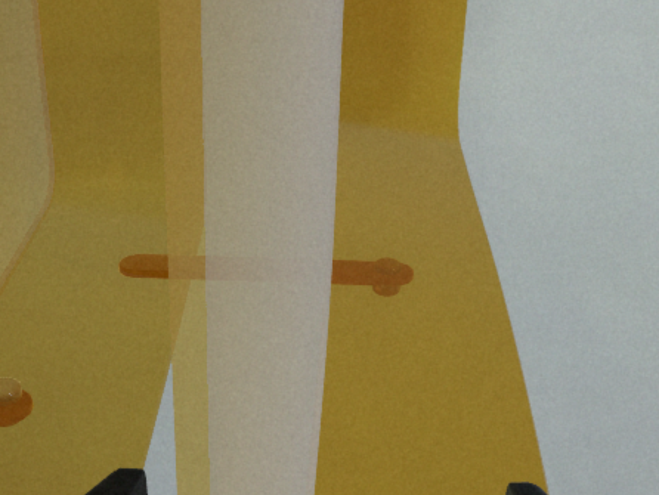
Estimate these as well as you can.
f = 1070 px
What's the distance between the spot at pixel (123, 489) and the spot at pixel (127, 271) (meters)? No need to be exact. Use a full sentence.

The distance from the spot at pixel (123, 489) to the spot at pixel (127, 271) is 0.21 metres.

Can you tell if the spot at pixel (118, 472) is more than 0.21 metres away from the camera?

Nope

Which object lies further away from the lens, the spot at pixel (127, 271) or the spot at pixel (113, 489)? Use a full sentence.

As for the spot at pixel (127, 271) and the spot at pixel (113, 489), the farther away is the spot at pixel (127, 271).

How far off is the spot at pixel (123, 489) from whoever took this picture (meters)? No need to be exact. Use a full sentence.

The camera is separated from the spot at pixel (123, 489) by 0.10 metres.

